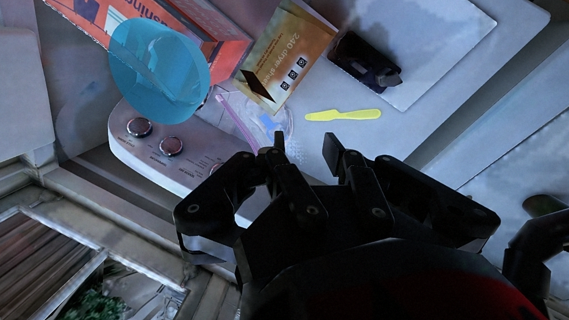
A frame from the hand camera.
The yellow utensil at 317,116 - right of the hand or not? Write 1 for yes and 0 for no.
1
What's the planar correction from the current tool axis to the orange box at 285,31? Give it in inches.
Shift 0.2in left and 3.9in up.
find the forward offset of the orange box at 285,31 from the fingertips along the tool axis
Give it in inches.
Close to 7.4in.
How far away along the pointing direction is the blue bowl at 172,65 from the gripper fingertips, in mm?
133mm.
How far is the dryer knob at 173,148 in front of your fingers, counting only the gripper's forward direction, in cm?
About 26.7cm, forward only.
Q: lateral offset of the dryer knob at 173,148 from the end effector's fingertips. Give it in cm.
My estimate is 26.0cm left.
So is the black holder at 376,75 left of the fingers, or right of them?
That's right.
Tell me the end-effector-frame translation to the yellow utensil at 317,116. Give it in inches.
Move the gripper 3.5in right, 2.9in down and 11.9in forward.
